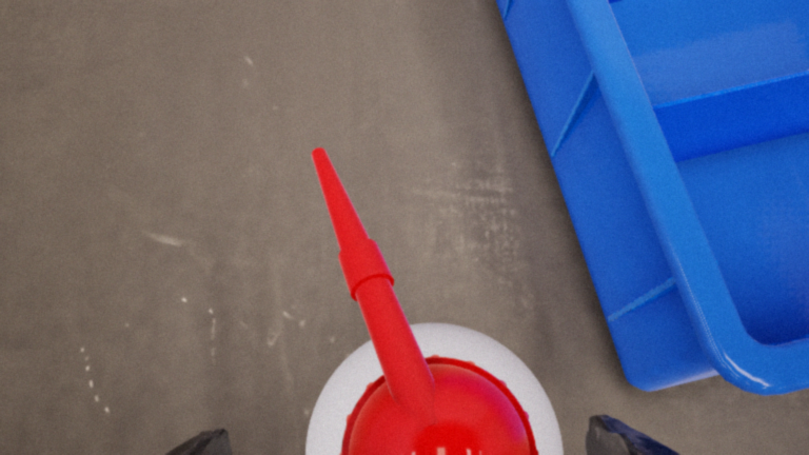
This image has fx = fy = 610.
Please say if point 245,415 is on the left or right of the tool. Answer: Left, judging by the image.
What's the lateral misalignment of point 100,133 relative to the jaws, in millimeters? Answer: About 133 mm to the left.
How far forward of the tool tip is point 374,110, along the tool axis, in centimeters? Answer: Approximately 16.8 cm.
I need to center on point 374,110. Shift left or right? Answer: left
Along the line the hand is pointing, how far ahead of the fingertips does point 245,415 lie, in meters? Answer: Estimated 0.061 m.
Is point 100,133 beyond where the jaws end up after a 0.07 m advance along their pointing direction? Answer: yes
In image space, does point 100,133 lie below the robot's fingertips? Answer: No.
